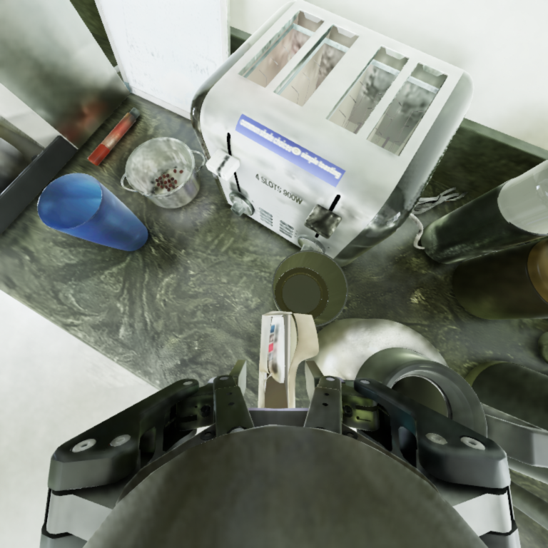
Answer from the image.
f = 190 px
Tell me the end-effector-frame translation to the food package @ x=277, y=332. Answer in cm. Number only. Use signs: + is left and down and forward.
[-0.2, -3.1, 0.6]
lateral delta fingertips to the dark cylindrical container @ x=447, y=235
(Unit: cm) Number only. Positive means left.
-28.3
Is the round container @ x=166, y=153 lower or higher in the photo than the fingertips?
higher
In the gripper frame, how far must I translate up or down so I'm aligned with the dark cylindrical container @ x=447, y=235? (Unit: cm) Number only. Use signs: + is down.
-16.3
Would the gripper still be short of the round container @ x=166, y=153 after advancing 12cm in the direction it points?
yes
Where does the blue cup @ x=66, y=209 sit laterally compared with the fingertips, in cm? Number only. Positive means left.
31.1
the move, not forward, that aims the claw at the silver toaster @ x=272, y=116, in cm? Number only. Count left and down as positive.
[0.3, -25.1]
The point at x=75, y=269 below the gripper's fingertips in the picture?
no
